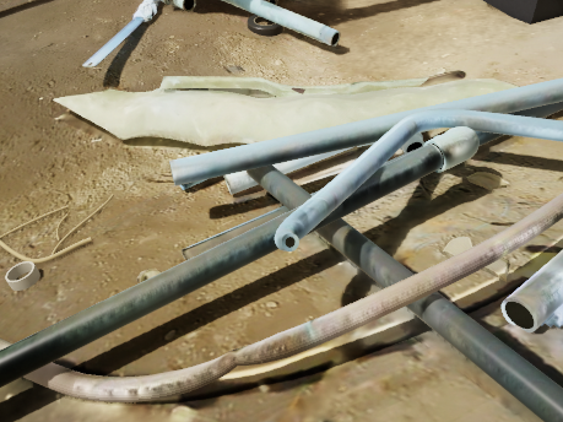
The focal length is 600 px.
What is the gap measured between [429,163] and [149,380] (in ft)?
1.198

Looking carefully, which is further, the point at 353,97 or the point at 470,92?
the point at 353,97

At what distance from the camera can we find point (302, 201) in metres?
0.674

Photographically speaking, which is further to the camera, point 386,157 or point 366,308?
point 386,157

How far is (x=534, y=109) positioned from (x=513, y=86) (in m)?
0.079

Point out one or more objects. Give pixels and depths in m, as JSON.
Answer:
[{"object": "pale gray pipe", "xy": [547, 296], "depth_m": 0.529}, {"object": "hand saw", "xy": [146, 6], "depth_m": 1.147}, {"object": "long brown tube", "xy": [136, 391], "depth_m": 0.517}]

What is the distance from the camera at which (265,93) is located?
96.3 cm

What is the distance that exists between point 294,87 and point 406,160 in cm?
37.5

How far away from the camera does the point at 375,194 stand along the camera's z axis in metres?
0.633

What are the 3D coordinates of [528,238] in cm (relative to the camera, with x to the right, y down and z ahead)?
(22.9, 2.6, 56.1)

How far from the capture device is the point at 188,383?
0.504 metres

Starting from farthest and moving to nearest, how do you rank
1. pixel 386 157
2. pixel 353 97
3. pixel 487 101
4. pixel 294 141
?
1. pixel 353 97
2. pixel 487 101
3. pixel 294 141
4. pixel 386 157

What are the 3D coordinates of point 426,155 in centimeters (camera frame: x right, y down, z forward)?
(15.6, -6.0, 65.4)

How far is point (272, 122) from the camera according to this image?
88.3 cm

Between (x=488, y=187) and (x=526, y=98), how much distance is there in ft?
0.464

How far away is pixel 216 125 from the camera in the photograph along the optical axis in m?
0.878

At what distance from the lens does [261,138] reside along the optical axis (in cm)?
86.9

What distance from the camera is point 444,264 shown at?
0.533m
